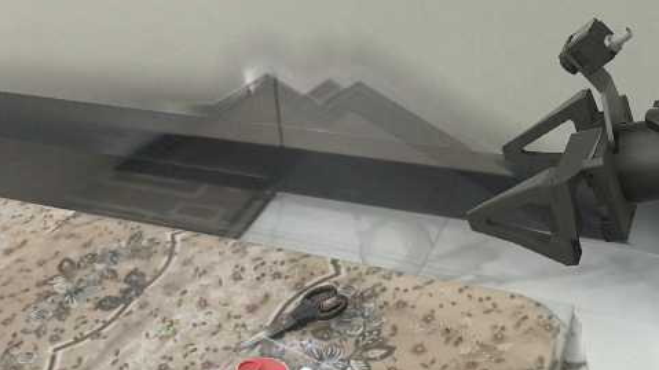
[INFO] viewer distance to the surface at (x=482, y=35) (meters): 1.77
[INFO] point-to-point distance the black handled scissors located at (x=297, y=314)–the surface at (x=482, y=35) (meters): 1.16
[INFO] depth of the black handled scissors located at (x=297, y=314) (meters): 0.74
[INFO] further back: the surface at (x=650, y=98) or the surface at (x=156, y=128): surface at (x=156, y=128)
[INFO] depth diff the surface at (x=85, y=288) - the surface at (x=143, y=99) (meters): -1.41
